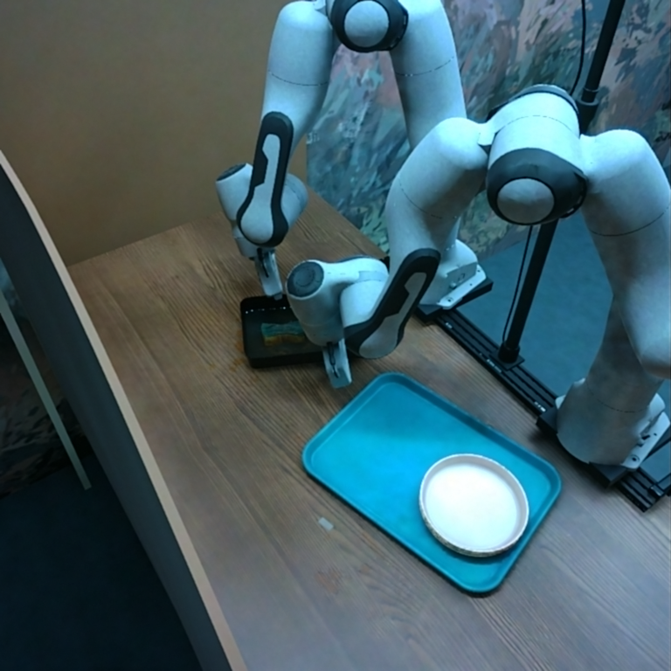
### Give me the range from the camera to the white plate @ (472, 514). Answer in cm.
111.9cm

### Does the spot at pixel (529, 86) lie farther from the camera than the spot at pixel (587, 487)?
yep

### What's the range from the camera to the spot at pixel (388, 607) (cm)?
102.5cm

